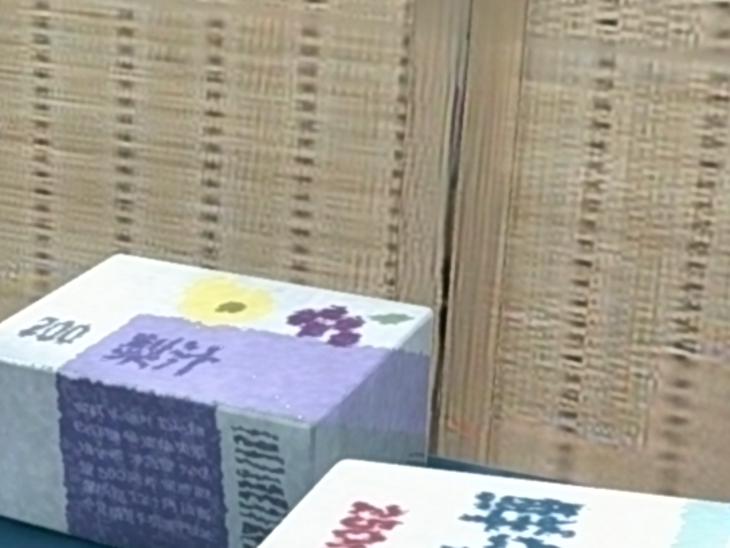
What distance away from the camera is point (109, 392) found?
0.351 m

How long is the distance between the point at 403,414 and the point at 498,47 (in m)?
0.589

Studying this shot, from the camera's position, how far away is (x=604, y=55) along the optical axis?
912mm

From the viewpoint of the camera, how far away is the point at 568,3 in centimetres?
91.8

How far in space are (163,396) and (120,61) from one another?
727 mm

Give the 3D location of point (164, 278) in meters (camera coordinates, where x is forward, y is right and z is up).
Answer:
(0.402, -0.048, -0.001)

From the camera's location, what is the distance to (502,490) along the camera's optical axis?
30.2cm

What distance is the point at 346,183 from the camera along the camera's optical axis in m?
1.003

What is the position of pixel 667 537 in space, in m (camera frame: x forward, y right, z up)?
(0.285, 0.050, -0.044)

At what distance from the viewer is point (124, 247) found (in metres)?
1.076

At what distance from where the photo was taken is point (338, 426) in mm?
345

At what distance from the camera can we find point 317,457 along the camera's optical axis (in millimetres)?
338

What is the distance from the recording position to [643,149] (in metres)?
0.909

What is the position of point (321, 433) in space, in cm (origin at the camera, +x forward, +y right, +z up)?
(33.7, -0.9, -3.2)
